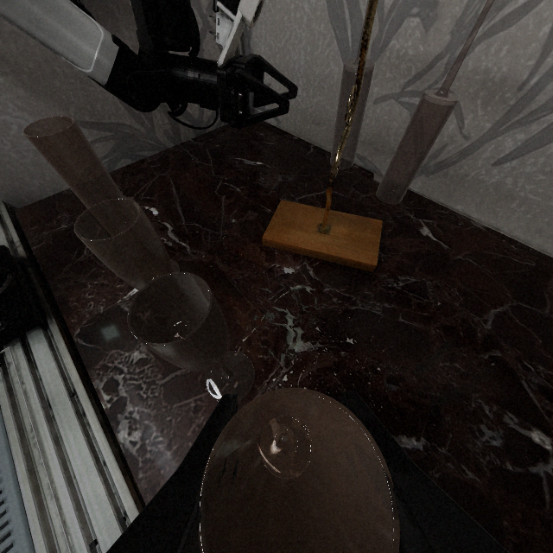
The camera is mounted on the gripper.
Query: If I'm looking through this camera, how far away is the clear wine glass at pixel (423, 126)?
a. 0.155 metres
b. 0.295 metres
Result: b
Query: If I'm looking through this camera, how far away is the wine glass rack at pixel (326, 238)?
a. 0.436 metres
b. 0.237 metres
Result: a
Query: Distance and direction, both horizontal and vertical, from the gripper's aim to the clear wine glass at pixel (423, 126)?
a. 0.183 metres right / 0.130 metres up
b. 0.183 metres left / 0.130 metres up
c. 0.183 metres right / 0.130 metres down
d. 0.183 metres left / 0.130 metres down
Result: a
Query: The wine glass rack - right of the hand or not?
a. Yes
b. No
Result: a
